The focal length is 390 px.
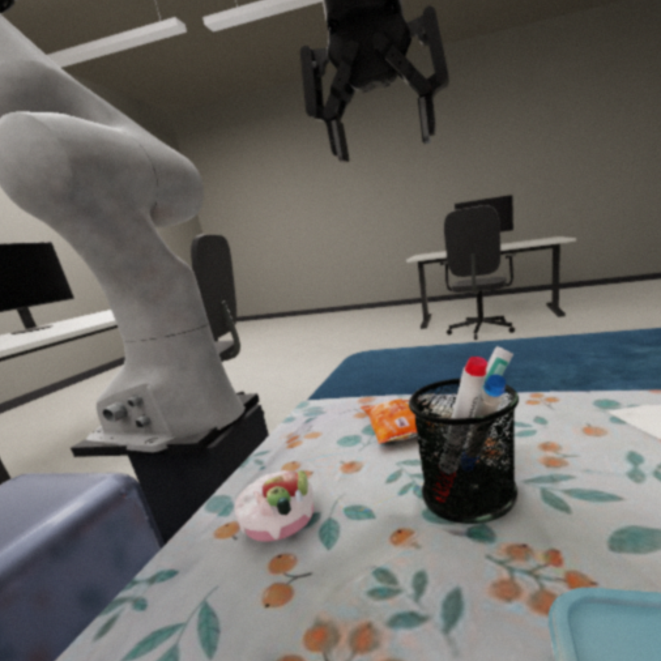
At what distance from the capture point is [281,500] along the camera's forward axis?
0.31 meters

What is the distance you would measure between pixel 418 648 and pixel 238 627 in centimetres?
12.2

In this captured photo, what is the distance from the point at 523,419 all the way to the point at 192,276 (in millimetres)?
474

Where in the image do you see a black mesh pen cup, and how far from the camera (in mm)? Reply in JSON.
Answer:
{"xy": [481, 487], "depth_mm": 280}

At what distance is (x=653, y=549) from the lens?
220 millimetres

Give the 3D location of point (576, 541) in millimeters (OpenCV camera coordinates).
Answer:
(188, 161, 243)

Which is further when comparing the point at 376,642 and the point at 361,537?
the point at 361,537

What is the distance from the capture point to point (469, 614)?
0.21 m

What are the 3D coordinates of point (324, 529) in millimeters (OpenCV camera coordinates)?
(3, 181, 322)

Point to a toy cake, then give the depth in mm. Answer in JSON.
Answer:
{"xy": [276, 510], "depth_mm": 319}

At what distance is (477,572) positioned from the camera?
239mm

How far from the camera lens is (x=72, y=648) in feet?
0.86

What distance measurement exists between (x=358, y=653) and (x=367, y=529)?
10.7 cm

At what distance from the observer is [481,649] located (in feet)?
0.61

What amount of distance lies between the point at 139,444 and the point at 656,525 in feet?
1.90

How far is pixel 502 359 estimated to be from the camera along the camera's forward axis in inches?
12.36

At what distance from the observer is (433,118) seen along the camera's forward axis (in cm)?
42.3
